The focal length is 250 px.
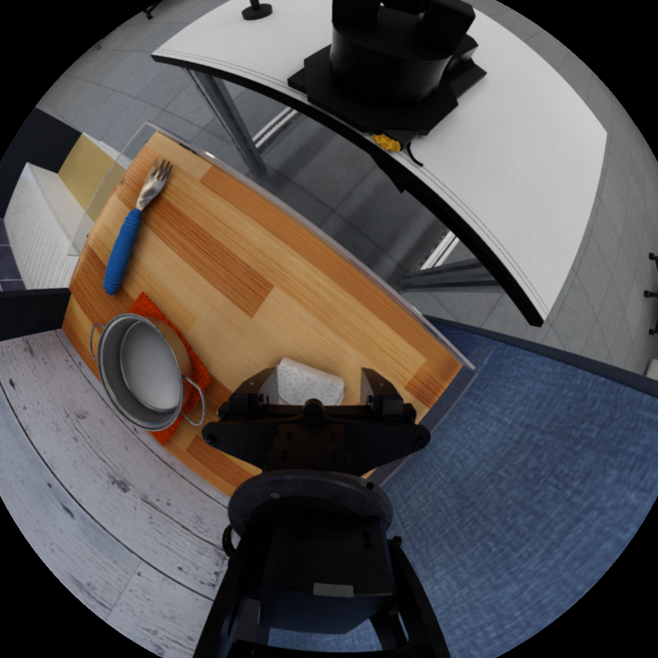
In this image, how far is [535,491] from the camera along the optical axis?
7.9 centimetres

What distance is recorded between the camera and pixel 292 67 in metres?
0.168

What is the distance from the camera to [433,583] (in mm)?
84

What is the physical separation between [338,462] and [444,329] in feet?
0.841

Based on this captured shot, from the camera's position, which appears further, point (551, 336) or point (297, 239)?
point (551, 336)

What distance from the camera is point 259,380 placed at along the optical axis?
13.6 centimetres

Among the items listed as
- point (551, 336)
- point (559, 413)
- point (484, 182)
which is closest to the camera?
point (559, 413)

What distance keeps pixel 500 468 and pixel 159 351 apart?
27.4cm

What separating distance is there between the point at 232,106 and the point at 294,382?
545 mm

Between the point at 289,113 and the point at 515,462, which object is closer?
the point at 515,462

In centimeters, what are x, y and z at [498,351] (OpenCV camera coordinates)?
(13.9, 1.9, 17.6)

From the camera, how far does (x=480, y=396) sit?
16.7cm

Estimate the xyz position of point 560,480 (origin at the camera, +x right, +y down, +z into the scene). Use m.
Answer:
(0.112, 0.073, 0.070)

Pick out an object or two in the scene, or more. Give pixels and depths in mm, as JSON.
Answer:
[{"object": "fork", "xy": [143, 198], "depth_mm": 175}, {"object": "silver metal pot", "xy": [151, 369], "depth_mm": 196}]

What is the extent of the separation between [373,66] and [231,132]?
0.458 meters

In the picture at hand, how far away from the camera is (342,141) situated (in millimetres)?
672

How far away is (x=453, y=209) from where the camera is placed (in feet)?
0.638

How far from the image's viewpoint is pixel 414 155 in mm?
186
